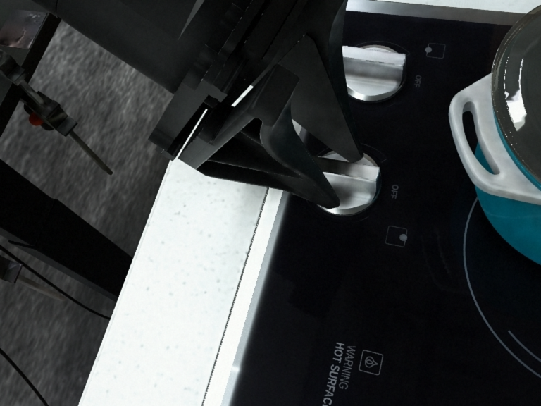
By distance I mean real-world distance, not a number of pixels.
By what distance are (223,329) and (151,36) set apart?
162 millimetres

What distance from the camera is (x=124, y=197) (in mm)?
1376

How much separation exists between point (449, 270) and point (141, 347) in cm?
17.1

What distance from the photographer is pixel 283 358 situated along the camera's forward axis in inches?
11.32

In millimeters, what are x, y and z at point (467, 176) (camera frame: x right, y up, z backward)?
(109, 15, -310)

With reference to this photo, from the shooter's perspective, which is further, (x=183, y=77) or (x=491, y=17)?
(x=491, y=17)

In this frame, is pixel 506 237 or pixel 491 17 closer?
pixel 506 237

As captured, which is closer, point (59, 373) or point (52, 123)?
point (52, 123)

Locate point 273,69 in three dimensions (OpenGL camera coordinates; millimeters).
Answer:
(1, 47, -195)

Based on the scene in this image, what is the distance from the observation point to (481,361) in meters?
0.27

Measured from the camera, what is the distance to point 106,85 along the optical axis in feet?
5.01

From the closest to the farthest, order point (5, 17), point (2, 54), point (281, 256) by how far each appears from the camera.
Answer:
1. point (281, 256)
2. point (2, 54)
3. point (5, 17)

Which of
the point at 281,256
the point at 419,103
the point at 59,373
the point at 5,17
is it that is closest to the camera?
the point at 281,256

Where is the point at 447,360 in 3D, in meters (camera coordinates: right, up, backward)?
(0.087, -0.077, -0.274)

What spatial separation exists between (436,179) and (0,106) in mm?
456

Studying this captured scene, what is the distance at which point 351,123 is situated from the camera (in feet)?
0.93

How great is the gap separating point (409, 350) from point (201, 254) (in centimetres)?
12.7

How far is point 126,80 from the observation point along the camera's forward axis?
1521mm

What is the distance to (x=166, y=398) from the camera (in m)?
0.29

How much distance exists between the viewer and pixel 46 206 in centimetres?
80.5

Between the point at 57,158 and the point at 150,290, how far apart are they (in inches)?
49.14

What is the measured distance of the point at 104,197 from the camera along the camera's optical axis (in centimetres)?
138.5

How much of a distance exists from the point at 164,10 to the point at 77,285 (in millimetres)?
1252
